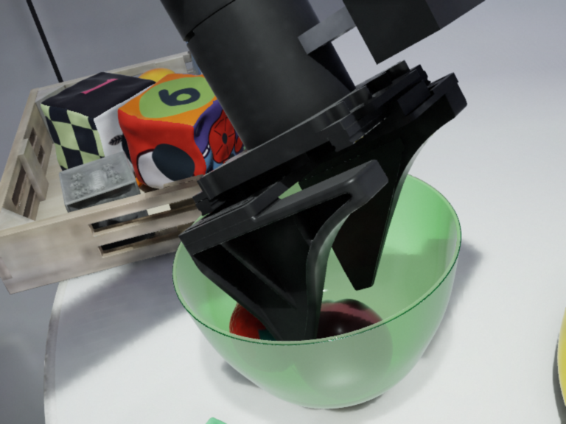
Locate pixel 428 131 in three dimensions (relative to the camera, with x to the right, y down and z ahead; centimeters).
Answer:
(6.8, -3.8, 31.2)

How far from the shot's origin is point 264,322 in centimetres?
31.6

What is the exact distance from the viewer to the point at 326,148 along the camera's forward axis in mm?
301

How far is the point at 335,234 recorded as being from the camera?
0.889 feet

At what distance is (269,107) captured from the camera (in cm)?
27.6

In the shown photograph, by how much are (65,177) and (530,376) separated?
36.2 centimetres

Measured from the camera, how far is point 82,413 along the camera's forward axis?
0.39 m

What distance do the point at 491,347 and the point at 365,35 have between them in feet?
0.74

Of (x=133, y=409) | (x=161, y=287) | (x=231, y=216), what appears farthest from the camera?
(x=161, y=287)

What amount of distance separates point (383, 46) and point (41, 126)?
21.16 inches

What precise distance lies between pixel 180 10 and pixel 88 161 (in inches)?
12.83

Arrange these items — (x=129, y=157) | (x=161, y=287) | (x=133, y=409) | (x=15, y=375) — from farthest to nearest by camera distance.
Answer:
(x=15, y=375)
(x=129, y=157)
(x=161, y=287)
(x=133, y=409)

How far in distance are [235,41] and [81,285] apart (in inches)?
11.34

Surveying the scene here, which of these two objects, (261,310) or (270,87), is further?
(261,310)

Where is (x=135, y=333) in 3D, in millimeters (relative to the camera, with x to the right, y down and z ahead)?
(-98, 81, 441)

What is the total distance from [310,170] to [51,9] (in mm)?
760

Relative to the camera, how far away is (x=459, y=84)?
650 mm

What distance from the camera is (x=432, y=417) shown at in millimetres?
346

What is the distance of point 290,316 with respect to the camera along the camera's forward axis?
1.011 ft

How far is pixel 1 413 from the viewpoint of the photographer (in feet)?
3.88

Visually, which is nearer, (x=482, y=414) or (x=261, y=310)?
(x=261, y=310)

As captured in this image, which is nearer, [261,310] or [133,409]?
[261,310]

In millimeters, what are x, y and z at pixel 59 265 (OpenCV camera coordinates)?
(-166, 40, 494)
